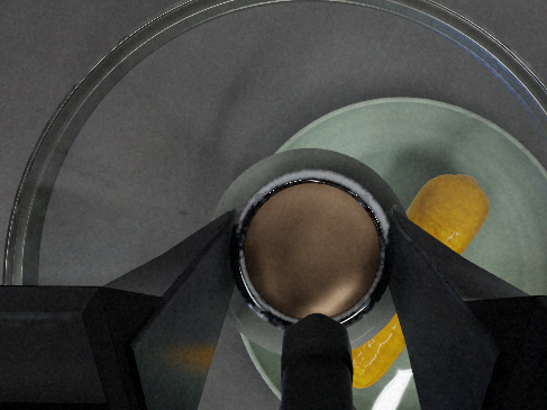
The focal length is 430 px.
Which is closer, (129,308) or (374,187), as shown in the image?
(129,308)

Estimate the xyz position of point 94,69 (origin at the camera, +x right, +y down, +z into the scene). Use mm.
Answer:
(-73, -56, 179)

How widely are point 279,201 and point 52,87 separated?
235 mm

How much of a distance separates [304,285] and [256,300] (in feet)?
0.044

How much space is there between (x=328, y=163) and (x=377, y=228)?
3.6cm

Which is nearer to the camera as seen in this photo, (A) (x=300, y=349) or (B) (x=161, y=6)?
(A) (x=300, y=349)

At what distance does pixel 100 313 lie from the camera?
6.3cm

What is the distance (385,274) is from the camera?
11.3cm

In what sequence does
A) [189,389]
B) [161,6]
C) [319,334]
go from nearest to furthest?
[319,334] → [189,389] → [161,6]

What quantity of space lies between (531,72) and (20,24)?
307mm

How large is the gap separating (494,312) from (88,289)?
0.063 metres

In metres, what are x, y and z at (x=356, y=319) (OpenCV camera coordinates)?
(0.022, 0.030, 0.113)

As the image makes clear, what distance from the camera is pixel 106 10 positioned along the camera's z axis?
28.8cm

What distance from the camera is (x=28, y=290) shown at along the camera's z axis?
0.063 metres

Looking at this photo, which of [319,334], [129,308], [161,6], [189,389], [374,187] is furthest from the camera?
[161,6]

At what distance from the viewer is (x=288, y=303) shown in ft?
0.372

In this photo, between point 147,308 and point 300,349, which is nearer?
point 300,349

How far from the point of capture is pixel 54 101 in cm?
28.5

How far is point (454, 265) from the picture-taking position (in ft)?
0.306

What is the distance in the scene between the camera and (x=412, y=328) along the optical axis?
106mm

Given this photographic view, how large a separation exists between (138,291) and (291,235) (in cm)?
4.2

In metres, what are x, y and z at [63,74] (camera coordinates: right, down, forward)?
(-0.136, -0.085, 0.286)

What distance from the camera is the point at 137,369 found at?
2.88 inches
